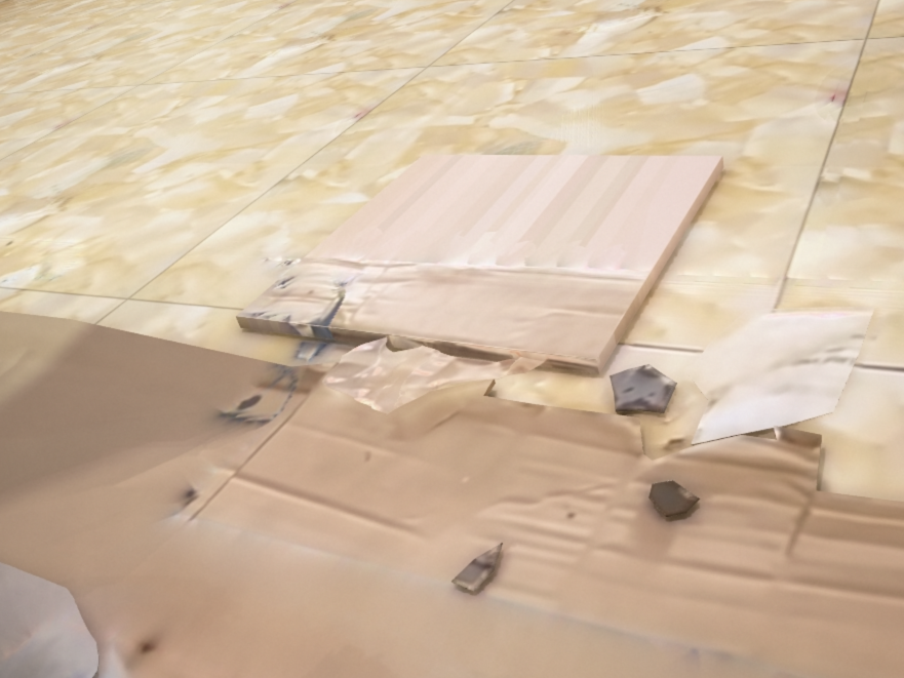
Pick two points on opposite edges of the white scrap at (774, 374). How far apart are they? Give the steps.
Physical size ~ 8.1 cm
Edge pixels: (691, 378), (850, 371)
Apparent size = sqrt((850 - 691)**2 + (378 - 371)**2) = 159 px
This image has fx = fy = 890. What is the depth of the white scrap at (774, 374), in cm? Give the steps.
Distance from the camera = focal length * physical size / apparent size = 890 * 8.1 / 159 = 45.3 cm
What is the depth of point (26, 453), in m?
0.550
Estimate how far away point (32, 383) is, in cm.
62.2
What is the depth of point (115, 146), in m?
1.070
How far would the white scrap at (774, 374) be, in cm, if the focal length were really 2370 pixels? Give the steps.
Distance from the camera = focal length * physical size / apparent size = 2370 * 8.1 / 159 = 120.7 cm
